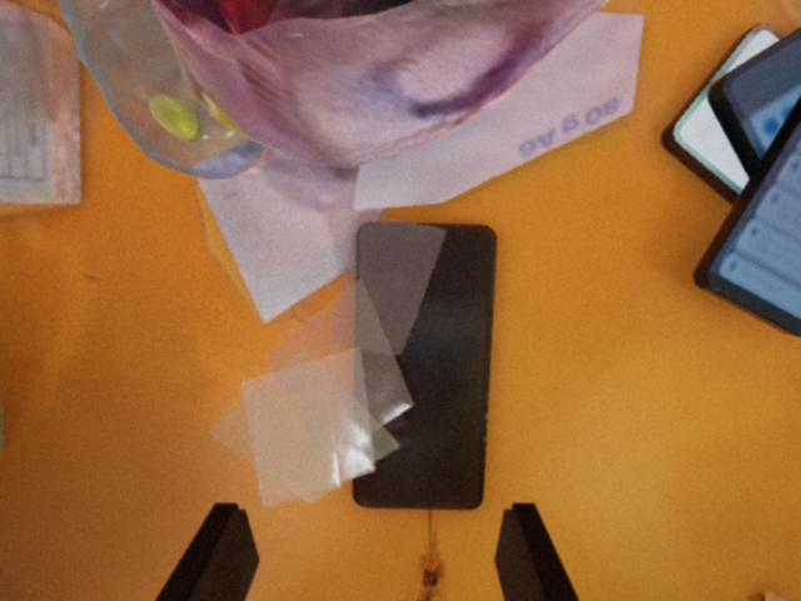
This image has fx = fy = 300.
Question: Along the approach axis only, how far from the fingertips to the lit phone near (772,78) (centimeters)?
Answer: Approx. 12.1 centimeters.

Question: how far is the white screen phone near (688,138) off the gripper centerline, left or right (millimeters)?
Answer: Right: 165 millimeters.

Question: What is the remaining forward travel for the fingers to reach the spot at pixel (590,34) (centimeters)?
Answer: Approx. 14.2 centimeters.

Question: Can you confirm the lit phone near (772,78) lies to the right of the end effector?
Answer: Yep.

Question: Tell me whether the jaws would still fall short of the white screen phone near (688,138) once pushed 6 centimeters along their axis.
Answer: Yep.

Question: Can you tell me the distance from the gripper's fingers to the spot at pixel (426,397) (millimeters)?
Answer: Approx. 80 millimeters.

